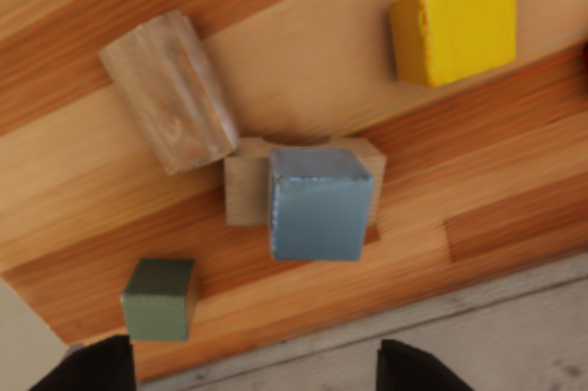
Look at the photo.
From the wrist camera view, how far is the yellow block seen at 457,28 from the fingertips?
approx. 11.8 cm
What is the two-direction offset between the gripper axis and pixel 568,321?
14.2 cm right; 2.8 cm down
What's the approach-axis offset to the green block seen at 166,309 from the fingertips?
approx. 7.5 cm
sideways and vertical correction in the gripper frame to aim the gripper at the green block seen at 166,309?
4.2 cm left; 2.5 cm down
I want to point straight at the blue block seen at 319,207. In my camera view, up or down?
up
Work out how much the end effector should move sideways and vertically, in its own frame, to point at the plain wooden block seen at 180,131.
2.7 cm left; 5.6 cm up
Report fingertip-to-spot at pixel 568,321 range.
approx. 16.1 cm
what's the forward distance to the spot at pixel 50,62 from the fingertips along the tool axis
approx. 8.0 cm
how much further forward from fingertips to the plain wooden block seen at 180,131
approx. 5.5 cm
